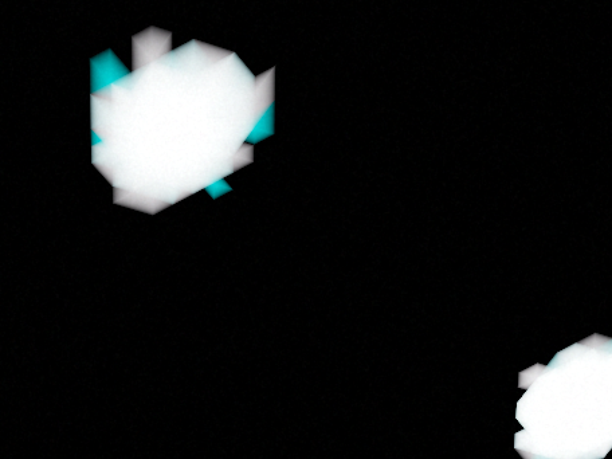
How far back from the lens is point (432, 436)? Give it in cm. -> 408
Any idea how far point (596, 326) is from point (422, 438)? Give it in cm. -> 25
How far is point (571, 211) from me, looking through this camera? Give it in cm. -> 395
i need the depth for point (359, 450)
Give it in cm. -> 406
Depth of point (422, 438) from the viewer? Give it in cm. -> 408
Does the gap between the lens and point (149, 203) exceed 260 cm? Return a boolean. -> true
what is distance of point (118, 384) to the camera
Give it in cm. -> 393
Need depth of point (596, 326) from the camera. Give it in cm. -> 405
